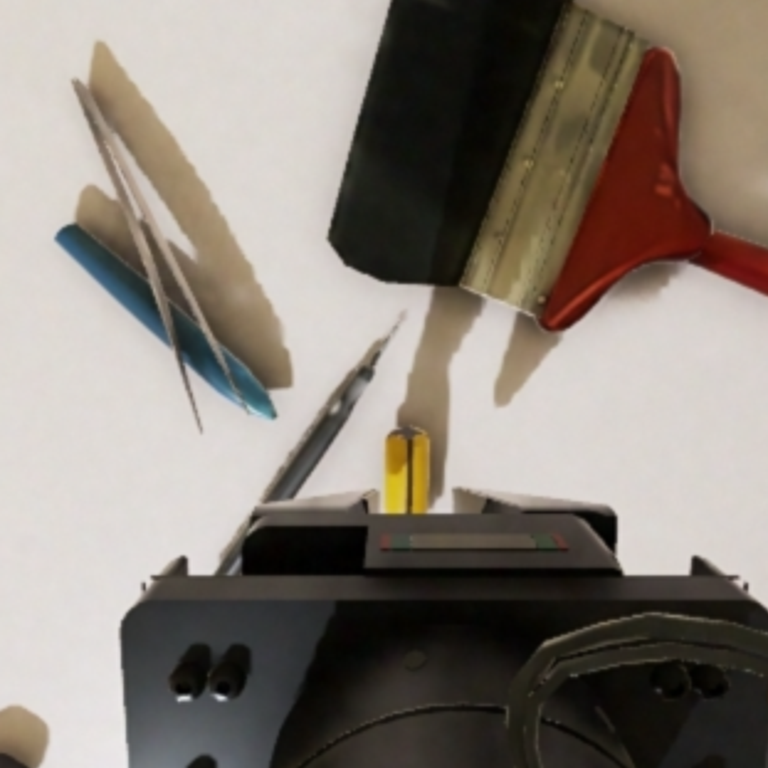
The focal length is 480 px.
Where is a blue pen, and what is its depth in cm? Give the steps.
Pixel: (80, 243)
Edge pixels: (61, 227), (162, 318)
Span in pixels = √((162 - 61)² + (318 - 227)²) = 136 px
Physical span ≈ 4.6 cm
Depth = focal length × physical span / span in pixels = 480 × 4.6 / 136 = 16.2 cm
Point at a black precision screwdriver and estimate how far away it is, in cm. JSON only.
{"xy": [324, 440], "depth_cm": 18.4}
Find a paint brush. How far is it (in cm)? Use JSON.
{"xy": [495, 60], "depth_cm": 15.5}
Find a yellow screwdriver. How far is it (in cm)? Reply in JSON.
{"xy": [401, 485], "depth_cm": 18.2}
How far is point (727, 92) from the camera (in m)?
0.168
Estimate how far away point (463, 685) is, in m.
0.062
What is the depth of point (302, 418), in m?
0.193
